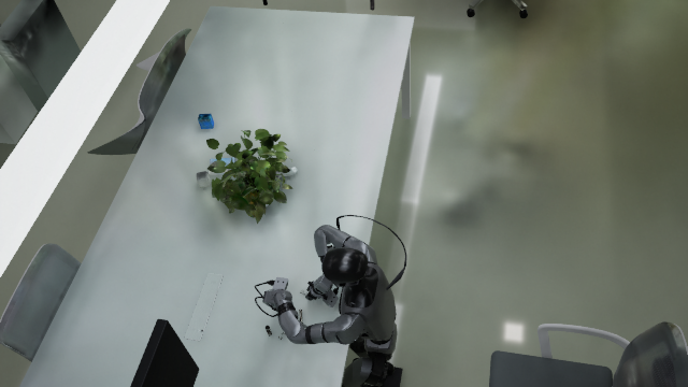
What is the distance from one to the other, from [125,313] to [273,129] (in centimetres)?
108.9

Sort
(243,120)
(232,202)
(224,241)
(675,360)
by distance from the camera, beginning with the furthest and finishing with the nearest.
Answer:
(243,120), (224,241), (232,202), (675,360)

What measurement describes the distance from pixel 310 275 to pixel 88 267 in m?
0.943

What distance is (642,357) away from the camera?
2.236 metres

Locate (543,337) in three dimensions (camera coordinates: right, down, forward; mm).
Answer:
(783, 563, 2510)

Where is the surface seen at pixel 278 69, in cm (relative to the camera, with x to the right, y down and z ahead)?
(-33.9, -64.8, 333.8)

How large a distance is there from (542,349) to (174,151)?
186.7 centimetres

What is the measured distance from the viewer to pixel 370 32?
3.455m

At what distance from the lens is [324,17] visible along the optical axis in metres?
3.567

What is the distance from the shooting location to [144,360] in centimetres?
154.2

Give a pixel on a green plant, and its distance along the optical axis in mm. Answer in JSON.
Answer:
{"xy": [251, 199], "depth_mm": 2662}

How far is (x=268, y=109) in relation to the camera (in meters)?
3.166

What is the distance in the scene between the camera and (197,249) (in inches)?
105.97

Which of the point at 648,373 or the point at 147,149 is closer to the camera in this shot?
the point at 648,373

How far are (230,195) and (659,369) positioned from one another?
1664mm

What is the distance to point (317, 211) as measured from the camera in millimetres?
2762

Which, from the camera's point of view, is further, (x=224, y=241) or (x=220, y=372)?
(x=224, y=241)

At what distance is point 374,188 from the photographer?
281.0 centimetres
